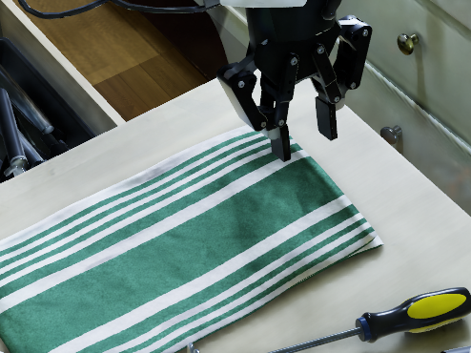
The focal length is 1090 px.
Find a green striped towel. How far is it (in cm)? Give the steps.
Position in the image: (182, 226)
Endpoints: (2, 340), (326, 174)
Size in the image = sqrt((326 - 2)^2 + (340 - 174)^2) = 364 px
True size ≈ 31.9 cm
Depth = focal length * true size / size in the image = 1090 * 31.9 / 364 = 95.5 cm
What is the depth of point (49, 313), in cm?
88.3
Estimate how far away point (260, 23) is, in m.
0.856
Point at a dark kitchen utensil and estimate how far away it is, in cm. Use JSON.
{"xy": [23, 102], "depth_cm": 127.6}
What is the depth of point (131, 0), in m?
2.591
